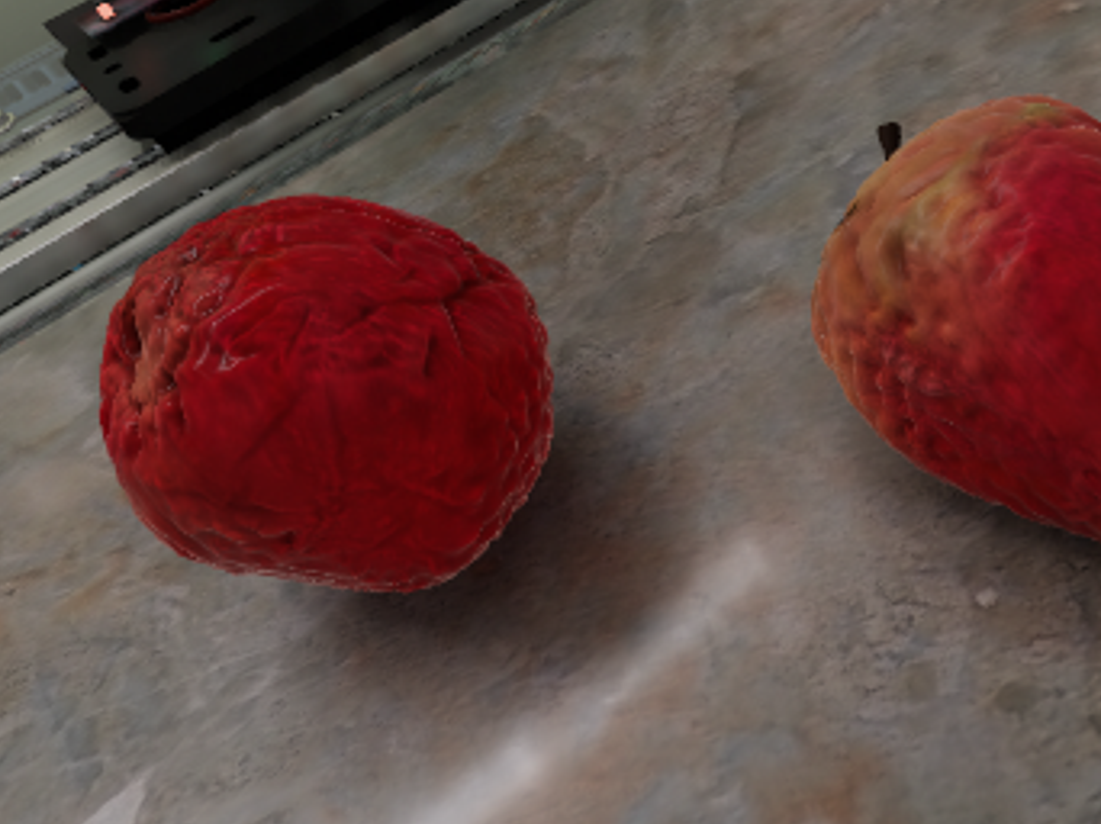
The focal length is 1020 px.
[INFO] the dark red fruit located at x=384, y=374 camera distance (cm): 14.1
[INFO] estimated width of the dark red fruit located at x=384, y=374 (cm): 6.8
